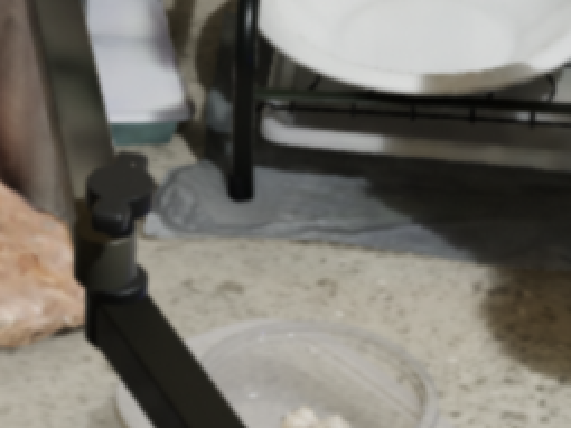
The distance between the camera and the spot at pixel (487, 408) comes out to 2.03 m.
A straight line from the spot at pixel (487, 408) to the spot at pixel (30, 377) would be 0.27 m long.
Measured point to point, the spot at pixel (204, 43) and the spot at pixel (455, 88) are 0.28 m apart.
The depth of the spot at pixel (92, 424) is 2.01 m.
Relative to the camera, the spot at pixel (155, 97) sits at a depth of 2.25 m.
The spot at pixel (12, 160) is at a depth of 2.13 m.
